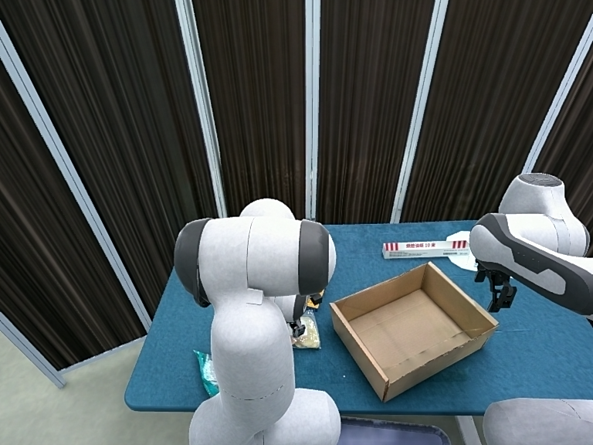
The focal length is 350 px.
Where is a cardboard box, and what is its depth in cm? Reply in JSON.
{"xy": [394, 341], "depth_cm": 109.5}
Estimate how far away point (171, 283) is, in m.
1.302
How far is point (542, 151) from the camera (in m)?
1.342
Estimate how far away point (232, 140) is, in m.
1.373
